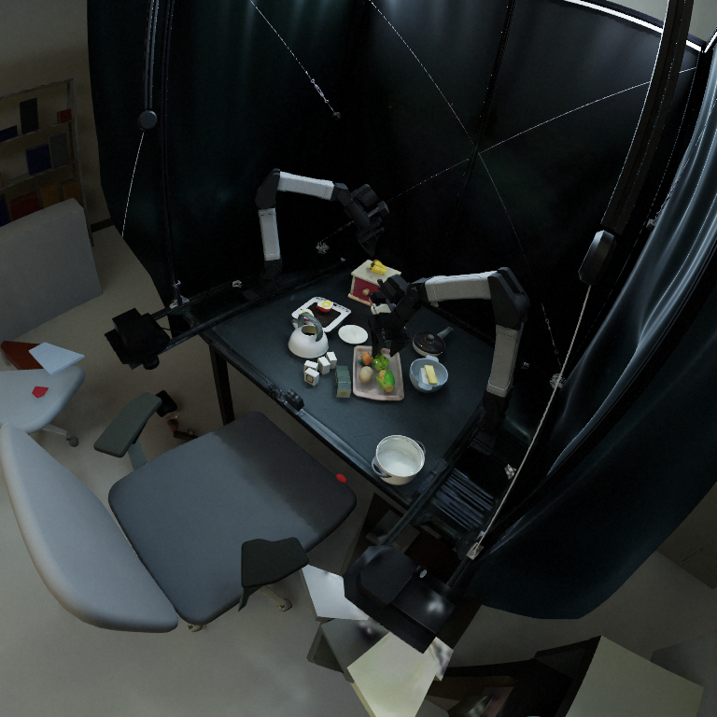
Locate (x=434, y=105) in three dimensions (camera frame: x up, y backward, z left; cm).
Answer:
(86.8, -100.6, -26.2)

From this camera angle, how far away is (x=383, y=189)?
1308mm

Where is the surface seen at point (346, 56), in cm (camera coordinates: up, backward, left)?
(119.1, -106.7, 4.6)

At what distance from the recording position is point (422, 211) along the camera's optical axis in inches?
49.28

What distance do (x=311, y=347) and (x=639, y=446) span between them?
2.917 feet

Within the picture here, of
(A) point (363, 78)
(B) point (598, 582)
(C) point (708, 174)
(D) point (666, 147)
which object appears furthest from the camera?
(A) point (363, 78)

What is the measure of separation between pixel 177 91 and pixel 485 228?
1077 mm

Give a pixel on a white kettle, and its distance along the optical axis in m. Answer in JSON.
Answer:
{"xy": [309, 347], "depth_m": 1.066}

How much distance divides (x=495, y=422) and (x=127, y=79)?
4.500ft

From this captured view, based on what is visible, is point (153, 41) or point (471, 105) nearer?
point (153, 41)

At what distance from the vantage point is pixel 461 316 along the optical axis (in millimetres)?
1358

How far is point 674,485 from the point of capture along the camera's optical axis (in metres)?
0.244

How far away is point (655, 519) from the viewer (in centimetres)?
25.8

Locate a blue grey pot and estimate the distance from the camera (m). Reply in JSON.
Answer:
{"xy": [439, 367], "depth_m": 1.101}

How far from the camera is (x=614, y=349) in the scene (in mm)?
755

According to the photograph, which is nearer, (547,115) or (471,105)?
(547,115)

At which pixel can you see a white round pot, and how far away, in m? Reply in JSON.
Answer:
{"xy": [410, 455], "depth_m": 0.879}

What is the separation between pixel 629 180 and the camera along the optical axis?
0.202m

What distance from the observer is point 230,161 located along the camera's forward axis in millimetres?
1045

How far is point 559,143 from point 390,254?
31.58 inches
